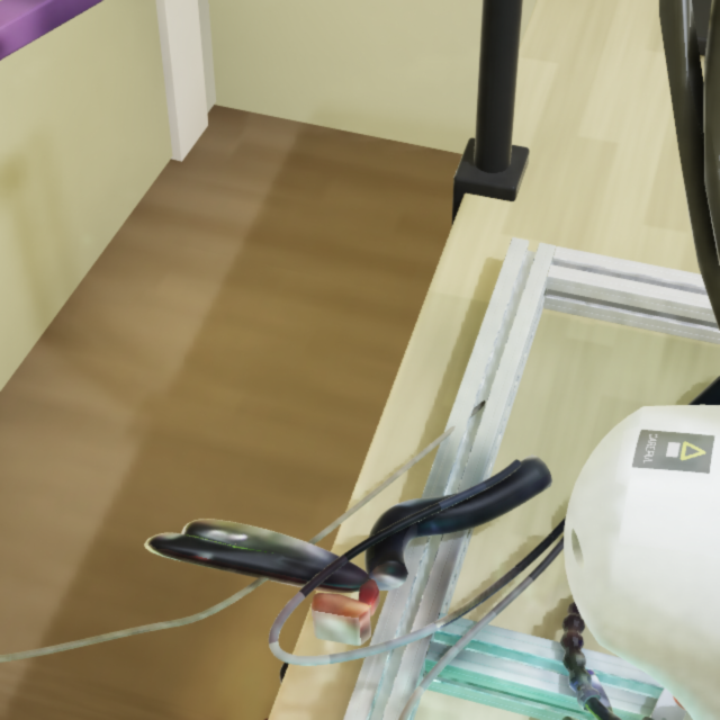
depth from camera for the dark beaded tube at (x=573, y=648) About 916 mm.
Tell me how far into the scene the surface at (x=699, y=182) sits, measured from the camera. Its depth is about 231 mm.
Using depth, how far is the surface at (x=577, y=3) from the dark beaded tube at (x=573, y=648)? ~787 mm
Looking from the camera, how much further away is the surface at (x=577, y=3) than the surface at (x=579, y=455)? My estimate is 397 mm.
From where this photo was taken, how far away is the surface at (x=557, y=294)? 1186 mm.
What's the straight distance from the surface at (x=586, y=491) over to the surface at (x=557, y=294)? It comes to 647 mm.
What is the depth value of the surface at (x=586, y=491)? It's about 551 mm away.
